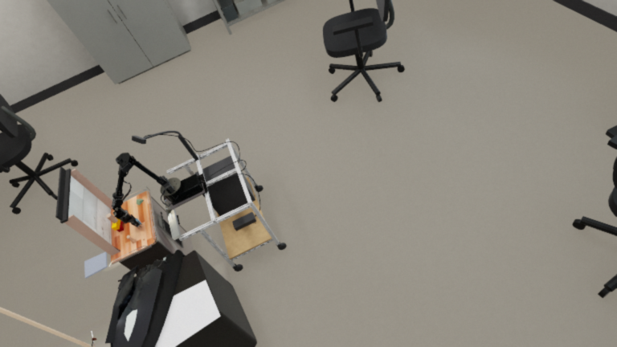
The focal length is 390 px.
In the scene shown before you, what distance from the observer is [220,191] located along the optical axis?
2378mm

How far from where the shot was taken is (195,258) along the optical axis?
2003 millimetres

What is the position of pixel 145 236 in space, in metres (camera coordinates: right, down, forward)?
(-0.872, 0.338, 2.111)

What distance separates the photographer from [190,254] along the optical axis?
2026mm

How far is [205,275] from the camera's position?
192.3cm

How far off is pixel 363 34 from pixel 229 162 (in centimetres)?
134.6

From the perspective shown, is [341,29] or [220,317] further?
[341,29]

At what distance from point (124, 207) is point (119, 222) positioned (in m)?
0.140

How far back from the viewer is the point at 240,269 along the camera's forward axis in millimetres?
2442

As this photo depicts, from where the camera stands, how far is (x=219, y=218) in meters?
2.063

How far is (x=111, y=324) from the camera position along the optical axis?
1.840 meters

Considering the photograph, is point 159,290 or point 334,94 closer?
point 159,290

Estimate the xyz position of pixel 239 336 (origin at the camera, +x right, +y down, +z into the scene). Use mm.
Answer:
(-351, 825, 1988)

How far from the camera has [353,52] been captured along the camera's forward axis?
9.128ft

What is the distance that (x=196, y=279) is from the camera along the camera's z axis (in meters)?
1.925

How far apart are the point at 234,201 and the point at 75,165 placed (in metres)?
1.977

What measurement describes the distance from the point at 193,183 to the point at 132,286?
0.589 m

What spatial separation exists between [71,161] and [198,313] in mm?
2496

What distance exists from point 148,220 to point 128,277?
1.124 ft

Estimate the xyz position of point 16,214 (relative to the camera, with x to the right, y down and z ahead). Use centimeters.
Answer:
(-248.4, 34.5, 335.1)

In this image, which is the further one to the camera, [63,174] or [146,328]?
[63,174]

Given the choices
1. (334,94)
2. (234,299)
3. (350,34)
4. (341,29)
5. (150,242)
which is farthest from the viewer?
(334,94)

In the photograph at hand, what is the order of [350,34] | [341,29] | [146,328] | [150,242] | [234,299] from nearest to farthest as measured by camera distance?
1. [146,328]
2. [150,242]
3. [234,299]
4. [341,29]
5. [350,34]
